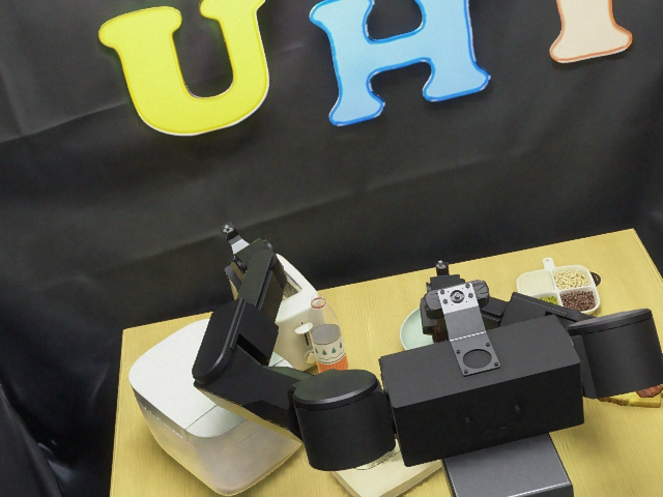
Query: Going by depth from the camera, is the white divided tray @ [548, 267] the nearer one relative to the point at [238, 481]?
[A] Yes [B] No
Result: B
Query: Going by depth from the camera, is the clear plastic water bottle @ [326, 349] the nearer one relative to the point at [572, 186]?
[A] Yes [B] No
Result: A
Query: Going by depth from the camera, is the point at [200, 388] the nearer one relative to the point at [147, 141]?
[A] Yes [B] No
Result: A
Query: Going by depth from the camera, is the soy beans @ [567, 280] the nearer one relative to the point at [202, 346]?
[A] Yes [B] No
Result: B
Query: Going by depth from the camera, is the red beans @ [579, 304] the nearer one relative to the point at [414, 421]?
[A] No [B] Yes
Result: A
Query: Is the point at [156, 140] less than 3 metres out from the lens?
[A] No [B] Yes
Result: B
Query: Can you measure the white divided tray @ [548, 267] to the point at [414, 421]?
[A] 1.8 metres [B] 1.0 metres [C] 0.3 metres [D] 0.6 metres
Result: B
